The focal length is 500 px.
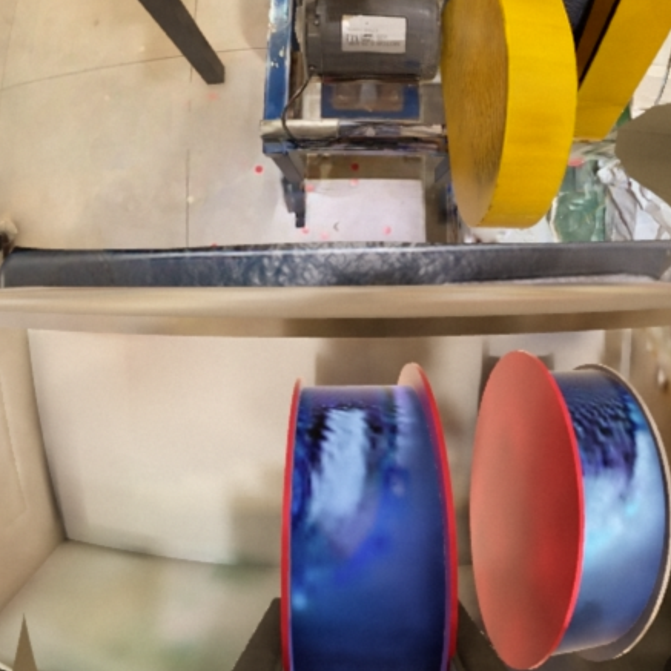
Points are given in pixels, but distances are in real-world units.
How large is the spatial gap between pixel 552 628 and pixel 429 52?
643mm

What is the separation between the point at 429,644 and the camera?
77 millimetres

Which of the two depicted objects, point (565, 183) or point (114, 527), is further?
point (565, 183)

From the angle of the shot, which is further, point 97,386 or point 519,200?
point 519,200

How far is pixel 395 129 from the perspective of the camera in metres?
0.657

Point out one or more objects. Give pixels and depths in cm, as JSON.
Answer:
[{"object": "blue spool", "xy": [562, 559], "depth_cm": 9.6}]

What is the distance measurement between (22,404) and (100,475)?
4.5cm

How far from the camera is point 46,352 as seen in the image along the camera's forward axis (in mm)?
187

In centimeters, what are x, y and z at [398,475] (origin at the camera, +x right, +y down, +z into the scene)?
(1.1, 2.6, 8.9)

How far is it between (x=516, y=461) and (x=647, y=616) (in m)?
0.059

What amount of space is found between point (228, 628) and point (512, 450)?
116mm

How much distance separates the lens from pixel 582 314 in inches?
2.81

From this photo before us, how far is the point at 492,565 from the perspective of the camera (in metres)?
0.147

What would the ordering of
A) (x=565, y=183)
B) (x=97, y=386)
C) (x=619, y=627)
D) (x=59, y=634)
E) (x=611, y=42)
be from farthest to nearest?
(x=565, y=183) > (x=611, y=42) > (x=97, y=386) > (x=59, y=634) > (x=619, y=627)

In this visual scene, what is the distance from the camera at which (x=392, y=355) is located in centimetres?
18.1

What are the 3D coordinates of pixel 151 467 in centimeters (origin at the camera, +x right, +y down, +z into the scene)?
(-7.6, 5.6, 19.2)

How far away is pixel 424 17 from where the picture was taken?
537 mm

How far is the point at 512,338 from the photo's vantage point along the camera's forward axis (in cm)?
17.9
